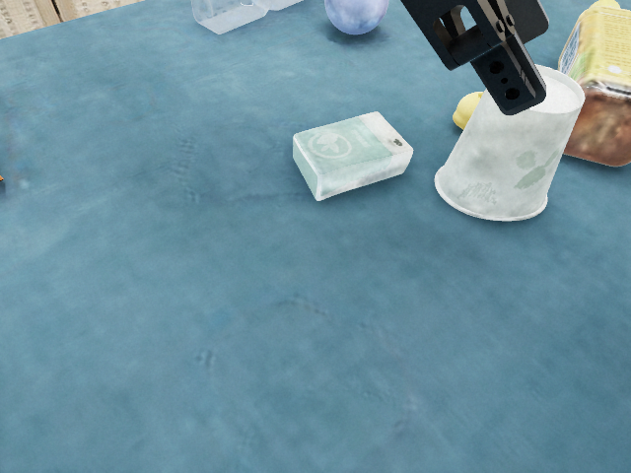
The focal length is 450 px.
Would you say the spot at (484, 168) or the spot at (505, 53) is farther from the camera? the spot at (484, 168)
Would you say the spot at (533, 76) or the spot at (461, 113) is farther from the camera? the spot at (461, 113)
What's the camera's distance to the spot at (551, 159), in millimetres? 266mm
